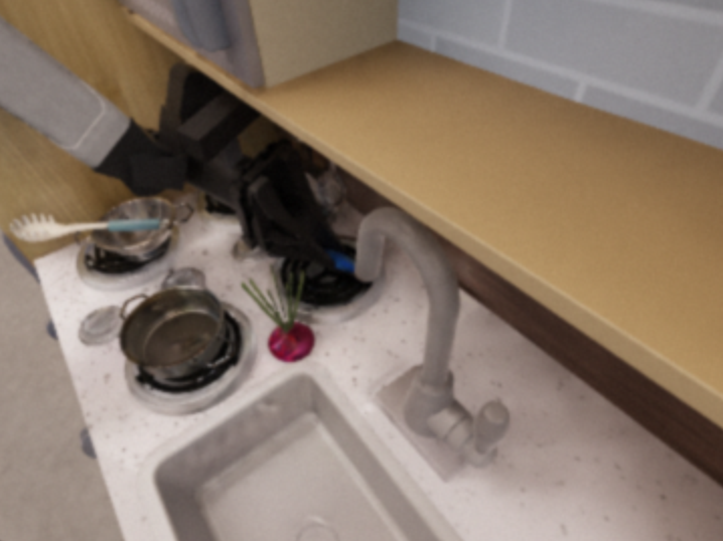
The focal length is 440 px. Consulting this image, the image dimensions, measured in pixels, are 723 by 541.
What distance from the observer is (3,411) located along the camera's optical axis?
1.06 meters

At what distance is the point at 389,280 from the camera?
497mm

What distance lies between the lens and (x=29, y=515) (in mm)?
881

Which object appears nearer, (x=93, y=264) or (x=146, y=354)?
(x=146, y=354)

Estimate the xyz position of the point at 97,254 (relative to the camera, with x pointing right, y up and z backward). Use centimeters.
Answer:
(-32.9, 1.9, -52.5)

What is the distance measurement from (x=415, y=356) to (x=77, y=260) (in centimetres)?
43.3

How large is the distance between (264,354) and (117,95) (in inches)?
14.25

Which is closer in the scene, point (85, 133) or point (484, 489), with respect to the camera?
point (484, 489)

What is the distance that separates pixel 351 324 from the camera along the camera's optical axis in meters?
0.46

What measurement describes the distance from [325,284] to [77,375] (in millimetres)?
270

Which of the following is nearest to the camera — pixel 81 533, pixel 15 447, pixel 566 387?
pixel 566 387

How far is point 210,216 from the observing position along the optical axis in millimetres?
577

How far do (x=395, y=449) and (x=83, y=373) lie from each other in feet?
1.06

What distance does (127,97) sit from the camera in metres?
0.52

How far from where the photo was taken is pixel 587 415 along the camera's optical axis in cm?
37.7

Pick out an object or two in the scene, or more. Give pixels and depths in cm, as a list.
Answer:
- pasta server [53, 226]: 49.8 cm
- purple onion [286, 338]: 42.1 cm
- faucet [431, 252]: 24.8 cm
- silver pot [190, 340]: 42.3 cm
- stove knob [105, 316]: 45.8 cm
- silver colander [139, 246]: 47.5 cm

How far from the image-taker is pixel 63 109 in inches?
13.59

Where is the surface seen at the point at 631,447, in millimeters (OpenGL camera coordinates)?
(215, -143, -357)
